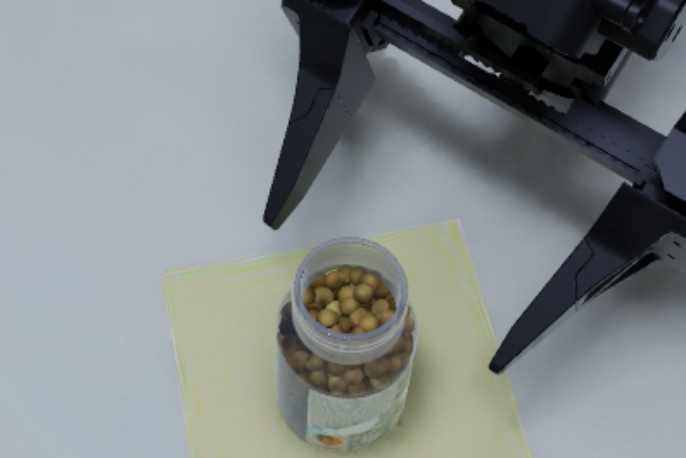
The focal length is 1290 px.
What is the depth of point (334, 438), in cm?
44.2
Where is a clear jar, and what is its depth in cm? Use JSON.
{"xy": [349, 367], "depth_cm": 40.4}
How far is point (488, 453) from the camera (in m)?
0.46
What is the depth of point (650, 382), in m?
0.47
